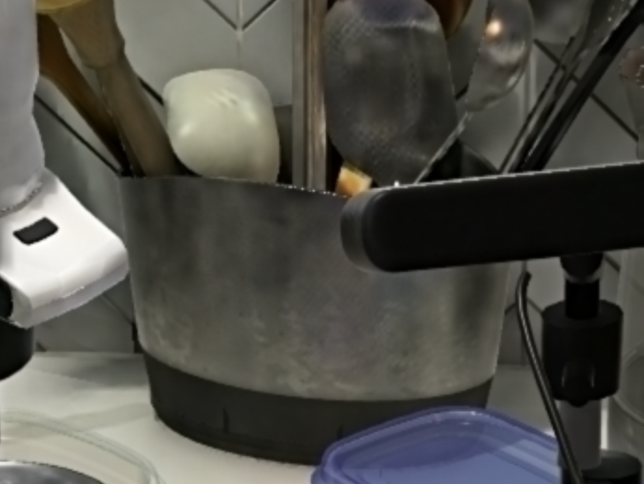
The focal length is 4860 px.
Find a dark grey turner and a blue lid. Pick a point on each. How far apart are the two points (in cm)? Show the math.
Dark grey turner: at (362, 49), depth ≈ 248.5 cm
Blue lid: at (483, 479), depth ≈ 232.0 cm
Gap across the image ≈ 22.4 cm
Depth gap = 248.5 - 232.0 = 16.5 cm
Distance = sqrt(gap across the image^2 + depth gap^2) = sqrt(22.4^2 + 16.5^2) = 27.8 cm
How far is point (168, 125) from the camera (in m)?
2.474
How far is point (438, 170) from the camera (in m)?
2.506
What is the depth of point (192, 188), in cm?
245.4
